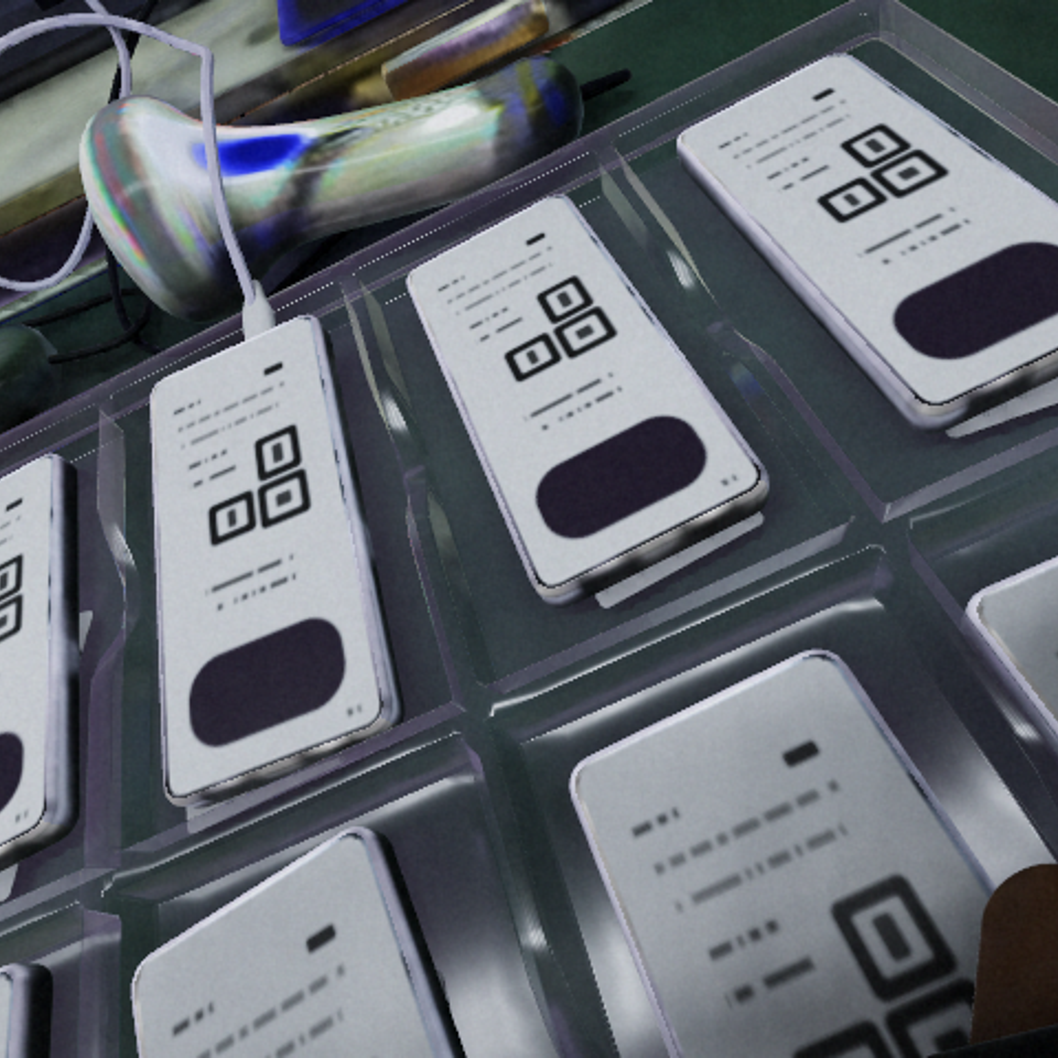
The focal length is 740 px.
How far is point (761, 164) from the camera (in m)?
0.23
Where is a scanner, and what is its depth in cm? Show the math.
Location: (477, 144)
Edge pixels: (227, 206), (581, 127)
Size in pixels = sqrt((581 - 227)^2 + (206 - 127)^2) = 363 px
True size: about 12.5 cm
Distance = focal length * true size / size in pixels = 740 * 12.5 / 363 = 25.5 cm
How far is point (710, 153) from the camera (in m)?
0.23
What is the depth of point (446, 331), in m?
0.23
